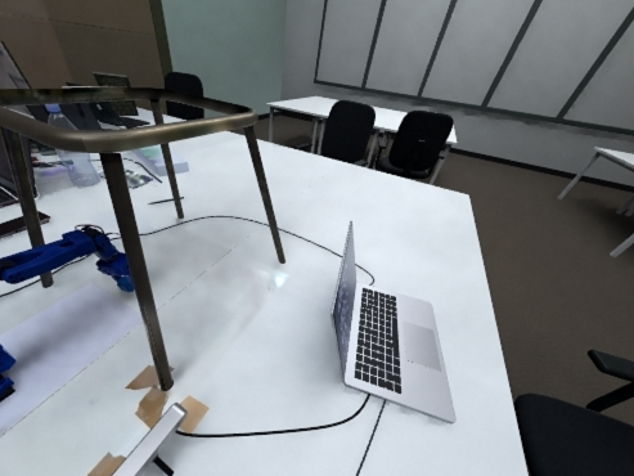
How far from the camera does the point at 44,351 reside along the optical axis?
0.416m

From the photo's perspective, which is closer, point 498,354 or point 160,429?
point 160,429

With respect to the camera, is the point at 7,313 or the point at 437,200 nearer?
the point at 7,313

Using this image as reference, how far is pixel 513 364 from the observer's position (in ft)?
4.973

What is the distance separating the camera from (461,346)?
0.639 m

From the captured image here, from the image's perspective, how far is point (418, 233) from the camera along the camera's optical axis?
42.25 inches

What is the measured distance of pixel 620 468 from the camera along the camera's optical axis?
2.352 ft

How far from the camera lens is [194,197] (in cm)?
100.5

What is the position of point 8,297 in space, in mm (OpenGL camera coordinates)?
(-750, -145, -486)

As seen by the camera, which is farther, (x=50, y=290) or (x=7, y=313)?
(x=50, y=290)

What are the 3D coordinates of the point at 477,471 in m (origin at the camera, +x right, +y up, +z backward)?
(0.269, -0.405, -0.431)

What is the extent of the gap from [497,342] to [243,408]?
2.136 feet

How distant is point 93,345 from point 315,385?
1.574 feet

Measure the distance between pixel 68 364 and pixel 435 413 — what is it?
72.9 centimetres

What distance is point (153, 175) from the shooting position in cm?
108.7

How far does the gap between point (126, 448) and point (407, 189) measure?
1512mm

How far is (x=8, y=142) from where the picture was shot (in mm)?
356

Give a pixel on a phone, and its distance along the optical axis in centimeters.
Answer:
(21, 224), 66.4 centimeters
